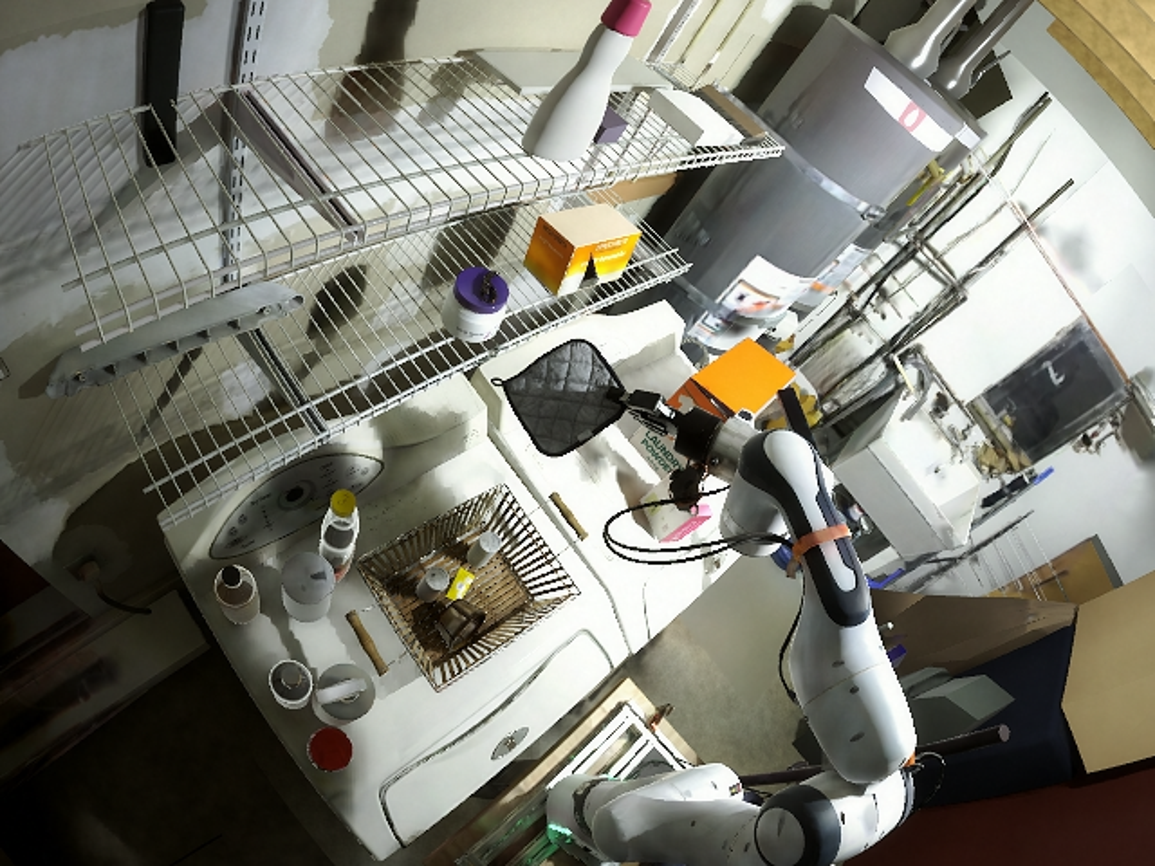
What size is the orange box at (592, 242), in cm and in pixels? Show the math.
Actual size ~ 22.9 cm
Edges: (523, 264), (637, 229)
Apparent size = sqrt((637 - 523)**2 + (264 - 229)**2) = 119 px
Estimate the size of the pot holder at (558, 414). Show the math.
Actual size ~ 16.8 cm
Edges: (520, 423), (609, 362)
Apparent size = sqrt((609 - 520)**2 + (423 - 362)**2) = 108 px
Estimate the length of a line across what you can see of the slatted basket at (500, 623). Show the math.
Actual size ~ 25.7 cm
Edges: (435, 518), (505, 647)
Apparent size = sqrt((505 - 435)**2 + (647 - 518)**2) = 147 px
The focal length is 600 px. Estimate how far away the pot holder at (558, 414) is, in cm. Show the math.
Depth = focal length * actual size / apparent size = 600 * 16.8 / 108 = 93.3 cm
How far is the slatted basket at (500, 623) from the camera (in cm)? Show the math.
Depth = focal length * actual size / apparent size = 600 * 25.7 / 147 = 104.9 cm
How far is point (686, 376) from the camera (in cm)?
164.2
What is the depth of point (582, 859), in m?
0.964
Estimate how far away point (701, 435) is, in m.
0.812
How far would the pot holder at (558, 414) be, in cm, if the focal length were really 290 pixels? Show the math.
Depth = focal length * actual size / apparent size = 290 * 16.8 / 108 = 45.1 cm
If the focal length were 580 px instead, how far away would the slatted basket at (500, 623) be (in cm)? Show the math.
Depth = focal length * actual size / apparent size = 580 * 25.7 / 147 = 101.4 cm
